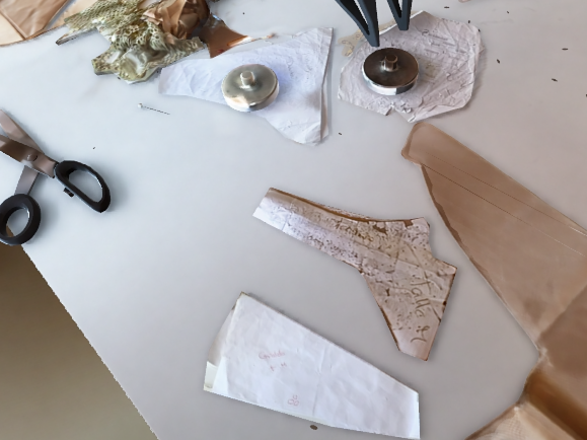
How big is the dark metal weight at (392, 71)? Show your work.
Real span ≈ 6.8 cm
Opposite edges: (362, 71), (418, 71)
Apparent span = 418 - 362 = 56 px
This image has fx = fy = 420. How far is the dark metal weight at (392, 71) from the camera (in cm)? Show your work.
Distance = focal length · real span / apparent span = 420 · 6.8 / 56 = 51.0 cm
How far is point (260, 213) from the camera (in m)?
0.445
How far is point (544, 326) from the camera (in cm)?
37.8
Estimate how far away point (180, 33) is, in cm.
56.3
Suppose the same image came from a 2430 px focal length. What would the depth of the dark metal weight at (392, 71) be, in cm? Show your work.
Distance = focal length · real span / apparent span = 2430 · 6.8 / 56 = 295.1 cm
